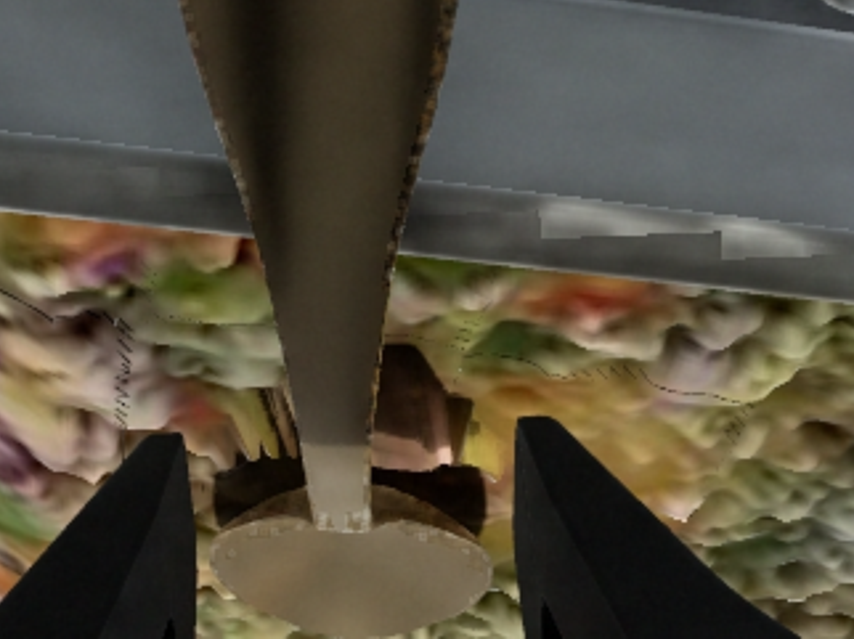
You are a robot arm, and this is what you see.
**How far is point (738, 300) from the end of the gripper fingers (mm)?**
64 millimeters

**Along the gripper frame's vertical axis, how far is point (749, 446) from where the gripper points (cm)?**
down by 4.0 centimeters

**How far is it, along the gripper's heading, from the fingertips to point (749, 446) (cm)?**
5.1 centimeters

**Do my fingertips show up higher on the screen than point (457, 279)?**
no

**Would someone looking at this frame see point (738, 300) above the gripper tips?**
yes

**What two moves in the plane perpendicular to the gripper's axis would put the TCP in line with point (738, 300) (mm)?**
right by 46 millimeters; down by 12 millimeters

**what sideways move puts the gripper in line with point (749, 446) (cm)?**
right by 5.4 centimeters

